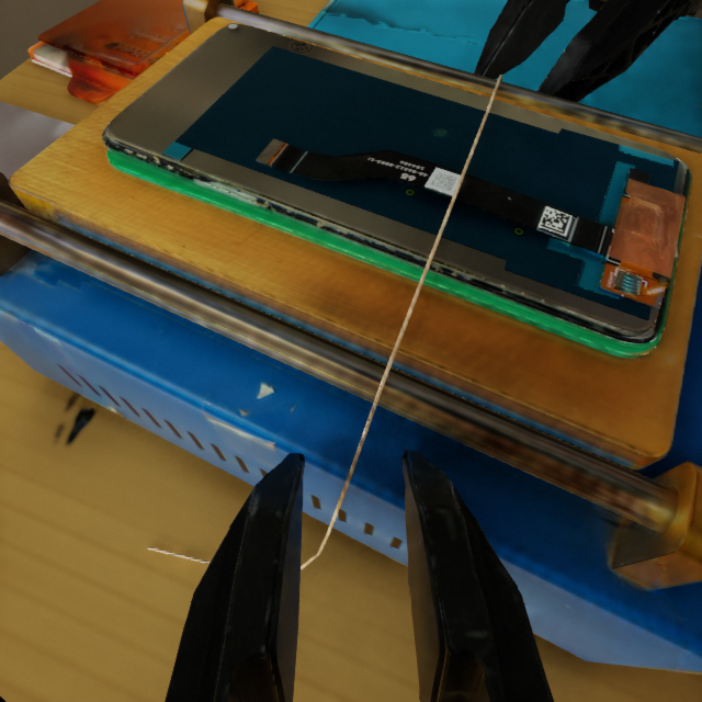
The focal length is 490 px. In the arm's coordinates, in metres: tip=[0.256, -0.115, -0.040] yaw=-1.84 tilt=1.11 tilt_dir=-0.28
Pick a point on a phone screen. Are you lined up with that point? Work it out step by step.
Phone screen: at (336, 135)
Where the gripper would land if it went straight down: (351, 468)
Error right in the picture ~ -0.005 m
Error up in the picture ~ 0.092 m
Picture right, in the arm's axes = (cos(yaw), sin(yaw)) = (cos(-1.84), sin(-1.84)) = (-0.266, -0.964)
Picture up, in the arm's axes = (-sin(yaw), cos(yaw)) = (0.964, -0.266)
Move = error right * picture right + error up * picture up = -0.005 * (-0.266, -0.964) + 0.092 * (0.964, -0.266) = (0.090, -0.020) m
Goal = tip + move = (0.256, -0.115) + (0.090, -0.020) = (0.346, -0.135) m
Length of the move = sqrt(0.090**2 + (-0.020)**2) = 0.092 m
Lined up (within 0.02 m)? 0.092 >= 0.02, so no
